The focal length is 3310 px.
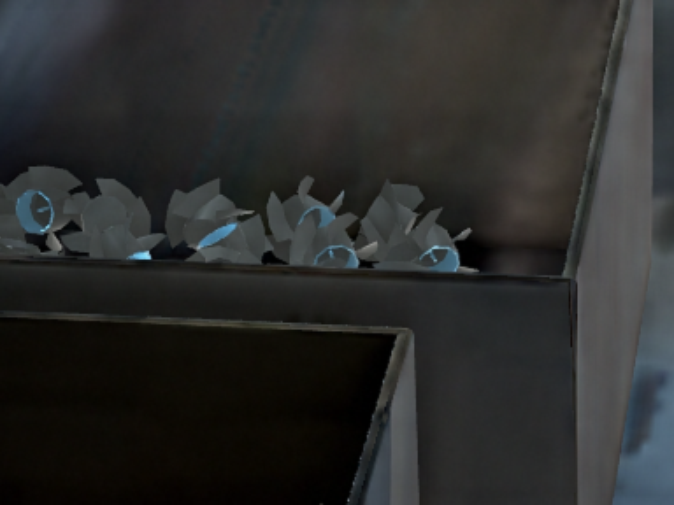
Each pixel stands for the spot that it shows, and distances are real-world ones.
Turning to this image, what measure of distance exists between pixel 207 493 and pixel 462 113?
0.43m

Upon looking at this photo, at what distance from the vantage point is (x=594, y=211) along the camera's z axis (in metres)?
1.29

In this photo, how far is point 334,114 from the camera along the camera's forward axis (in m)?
1.63

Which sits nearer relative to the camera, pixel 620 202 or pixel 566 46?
pixel 620 202

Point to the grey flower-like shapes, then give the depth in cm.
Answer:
(315, 242), 158.6 cm

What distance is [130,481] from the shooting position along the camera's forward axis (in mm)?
1243

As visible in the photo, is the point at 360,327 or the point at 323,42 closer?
the point at 360,327

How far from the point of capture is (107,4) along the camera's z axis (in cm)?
162.6

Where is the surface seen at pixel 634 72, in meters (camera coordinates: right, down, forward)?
(0.133, -0.080, 1.479)

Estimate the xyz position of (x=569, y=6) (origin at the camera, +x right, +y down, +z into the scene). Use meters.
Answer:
(0.111, -0.118, 1.587)

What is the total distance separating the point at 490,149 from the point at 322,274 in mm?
402

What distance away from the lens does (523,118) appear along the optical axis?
1.62 meters

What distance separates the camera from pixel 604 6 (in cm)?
158.4

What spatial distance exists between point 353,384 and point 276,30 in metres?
0.44

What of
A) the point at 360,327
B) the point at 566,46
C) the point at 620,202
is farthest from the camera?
the point at 566,46

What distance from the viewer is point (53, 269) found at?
4.125ft

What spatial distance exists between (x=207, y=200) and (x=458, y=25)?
0.491 ft

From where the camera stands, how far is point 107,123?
165.6 centimetres
